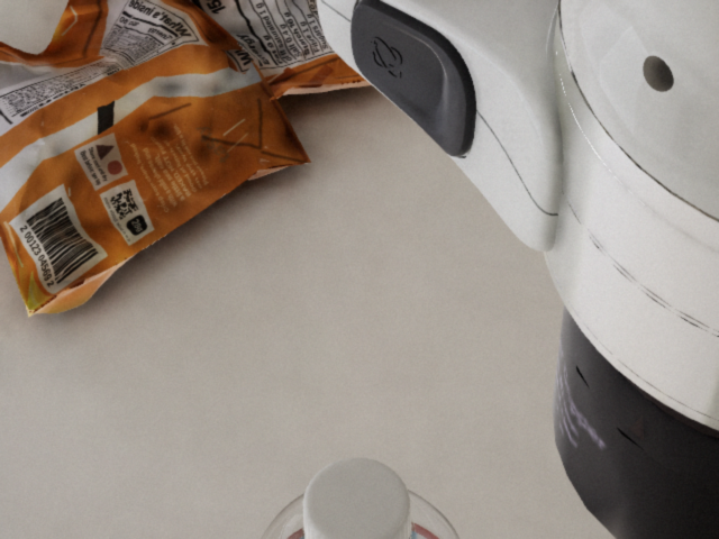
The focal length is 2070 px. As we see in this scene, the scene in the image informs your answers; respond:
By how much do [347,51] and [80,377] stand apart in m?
0.459

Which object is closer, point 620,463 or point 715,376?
point 715,376

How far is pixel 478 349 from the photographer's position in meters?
0.794

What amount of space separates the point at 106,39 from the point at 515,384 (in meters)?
0.214

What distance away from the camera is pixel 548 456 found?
76.4 cm

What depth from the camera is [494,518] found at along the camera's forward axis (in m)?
0.749

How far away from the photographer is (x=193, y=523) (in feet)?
2.455

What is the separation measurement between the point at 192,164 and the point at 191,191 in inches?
0.45

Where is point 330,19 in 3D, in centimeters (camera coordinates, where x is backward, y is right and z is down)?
(-34.6, -0.5, -4.2)

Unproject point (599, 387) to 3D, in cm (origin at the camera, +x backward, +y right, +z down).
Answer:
(-33.6, 3.9, 1.9)

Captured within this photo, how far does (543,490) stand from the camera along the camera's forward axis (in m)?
0.756

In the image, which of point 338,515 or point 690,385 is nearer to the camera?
point 690,385

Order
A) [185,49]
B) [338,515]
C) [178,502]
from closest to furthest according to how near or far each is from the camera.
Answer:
[338,515], [178,502], [185,49]

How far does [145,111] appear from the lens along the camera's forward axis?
815 millimetres

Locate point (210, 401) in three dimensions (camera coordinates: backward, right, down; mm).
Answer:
(-780, -56, 50)

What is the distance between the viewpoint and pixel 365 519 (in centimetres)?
52.3

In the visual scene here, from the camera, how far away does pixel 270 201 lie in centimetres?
83.9

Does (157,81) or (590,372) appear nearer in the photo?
(590,372)

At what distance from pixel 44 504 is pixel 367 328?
0.141 metres

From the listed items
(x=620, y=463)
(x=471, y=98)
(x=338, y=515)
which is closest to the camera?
(x=471, y=98)

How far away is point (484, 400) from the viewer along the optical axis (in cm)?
78.0

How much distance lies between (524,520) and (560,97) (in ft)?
1.531

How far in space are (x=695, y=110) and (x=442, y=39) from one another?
0.211 feet
